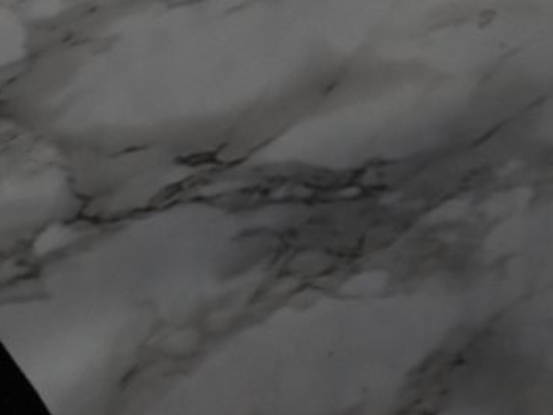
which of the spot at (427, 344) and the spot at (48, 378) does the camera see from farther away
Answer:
the spot at (48, 378)
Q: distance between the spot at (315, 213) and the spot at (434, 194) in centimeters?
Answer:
3.6 centimeters
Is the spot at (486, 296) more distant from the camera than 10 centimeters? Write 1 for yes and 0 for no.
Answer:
1
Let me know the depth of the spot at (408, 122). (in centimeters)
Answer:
18.2 centimeters
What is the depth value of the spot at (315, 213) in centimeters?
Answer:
18.0 centimeters
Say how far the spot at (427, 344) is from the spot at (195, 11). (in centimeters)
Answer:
15.2 centimeters
